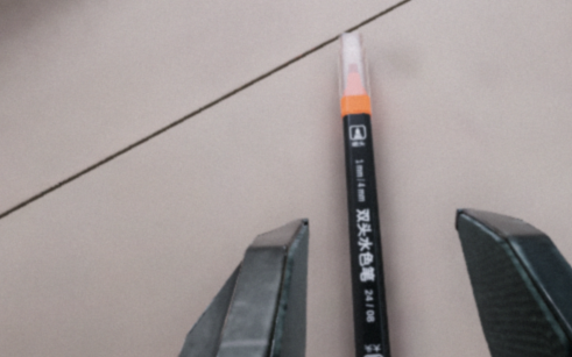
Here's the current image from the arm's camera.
The depth of the orange-capped pen at (365, 261) is 12.0 centimeters.
The distance between the lens and the spot at (310, 1) is 17.1 centimeters.
The spot at (466, 290) appears at a camera distance of 12.4 centimeters.
The spot at (450, 221) sits 13.2 centimeters from the camera.
Relative to the camera, the spot at (234, 308) sits at a depth of 6.2 centimeters.
The distance between the lens and the spot at (56, 342) is 13.9 centimeters.
In this image, the depth of the spot at (330, 93) is roughly 15.5 centimeters.
A straight line from the spot at (450, 221) to the orange-capped pen at (365, 261) would be 3.5 centimeters long.
